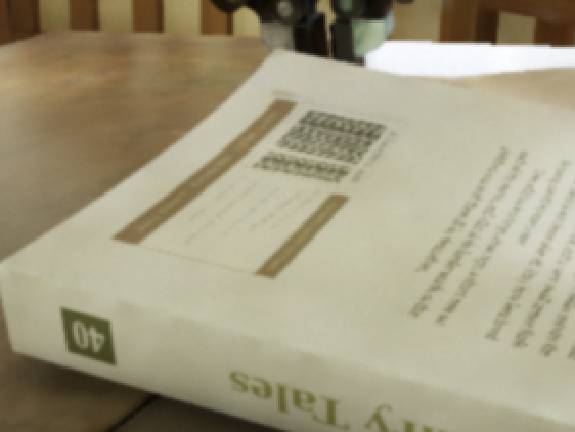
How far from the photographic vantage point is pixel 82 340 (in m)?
0.228

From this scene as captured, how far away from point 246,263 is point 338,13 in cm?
15.4

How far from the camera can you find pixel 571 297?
22.0cm

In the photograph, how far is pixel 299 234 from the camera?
243 millimetres

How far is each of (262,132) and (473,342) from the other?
104 millimetres

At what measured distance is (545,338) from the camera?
206 millimetres

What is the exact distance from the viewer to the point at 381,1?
36.2 cm

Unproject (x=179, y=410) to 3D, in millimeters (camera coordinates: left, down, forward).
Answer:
(21, 39, 221)

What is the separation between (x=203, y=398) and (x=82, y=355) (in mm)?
28

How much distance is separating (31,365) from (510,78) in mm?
242

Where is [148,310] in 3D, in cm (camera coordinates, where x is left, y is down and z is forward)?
(2.7, 1.8, 21.5)

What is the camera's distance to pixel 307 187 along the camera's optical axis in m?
0.263

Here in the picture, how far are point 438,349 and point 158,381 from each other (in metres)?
0.058

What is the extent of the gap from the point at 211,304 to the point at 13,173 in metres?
0.187

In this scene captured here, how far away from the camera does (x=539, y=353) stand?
20.2 centimetres

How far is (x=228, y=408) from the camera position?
0.218m

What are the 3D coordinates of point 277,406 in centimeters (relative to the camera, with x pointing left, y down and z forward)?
(0.2, 3.6, 21.1)

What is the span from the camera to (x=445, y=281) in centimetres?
22.6
